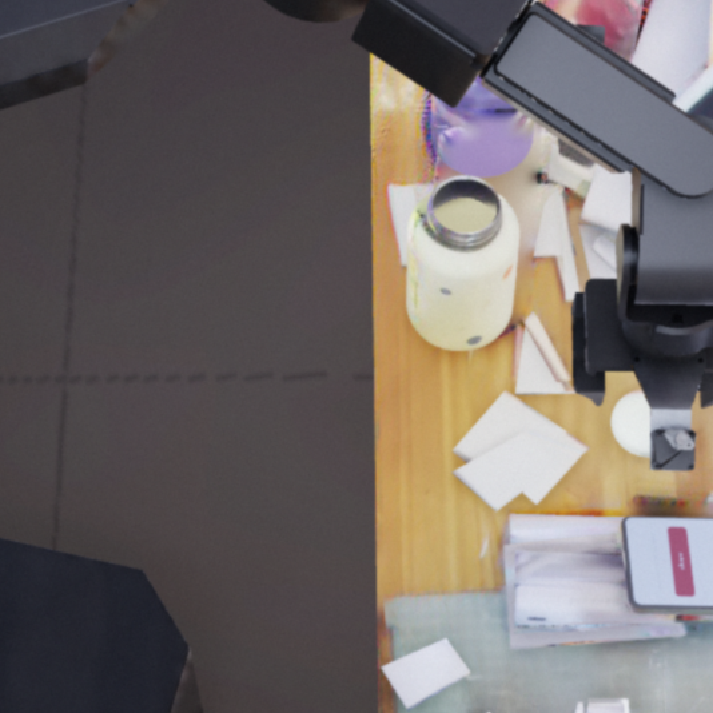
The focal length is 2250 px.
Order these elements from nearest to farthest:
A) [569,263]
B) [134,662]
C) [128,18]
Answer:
[128,18]
[569,263]
[134,662]

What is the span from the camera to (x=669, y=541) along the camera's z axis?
4.848 feet

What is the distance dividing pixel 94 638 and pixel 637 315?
778 millimetres

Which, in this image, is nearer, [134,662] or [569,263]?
[569,263]

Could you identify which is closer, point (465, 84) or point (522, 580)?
point (465, 84)

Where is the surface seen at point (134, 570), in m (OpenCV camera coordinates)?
(-0.199, 0.192, 2.013)

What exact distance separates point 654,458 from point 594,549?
13.5 centimetres

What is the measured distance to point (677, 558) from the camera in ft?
4.819

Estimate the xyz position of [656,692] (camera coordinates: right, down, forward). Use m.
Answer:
(0.194, 0.217, 1.453)

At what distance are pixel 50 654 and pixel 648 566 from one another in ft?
2.294

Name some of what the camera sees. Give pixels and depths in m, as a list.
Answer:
- cream jar (443,243): 1.482 m
- small white scrap (549,236): 1.621 m

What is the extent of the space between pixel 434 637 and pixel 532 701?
7.7cm

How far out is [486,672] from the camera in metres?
1.461

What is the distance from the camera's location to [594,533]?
1502mm

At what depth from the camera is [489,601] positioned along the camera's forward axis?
1.485m

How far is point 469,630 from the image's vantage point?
1.475m

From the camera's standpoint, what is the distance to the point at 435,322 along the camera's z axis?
60.88 inches

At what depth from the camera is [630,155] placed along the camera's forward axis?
1316 millimetres
